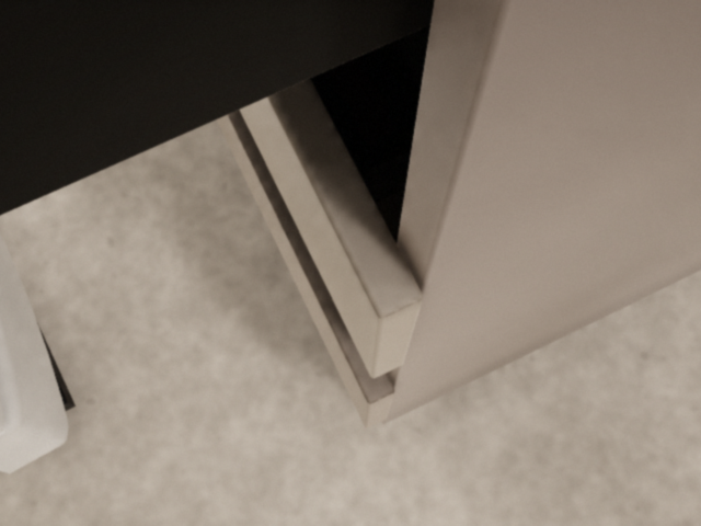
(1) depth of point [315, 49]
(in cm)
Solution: The camera is 22.7 cm from point [315, 49].
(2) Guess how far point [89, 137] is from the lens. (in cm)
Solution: Depth: 21.5 cm.
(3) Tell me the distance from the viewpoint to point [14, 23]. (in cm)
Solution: The camera is 16.7 cm from point [14, 23].
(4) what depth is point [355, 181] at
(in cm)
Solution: About 34.7 cm.
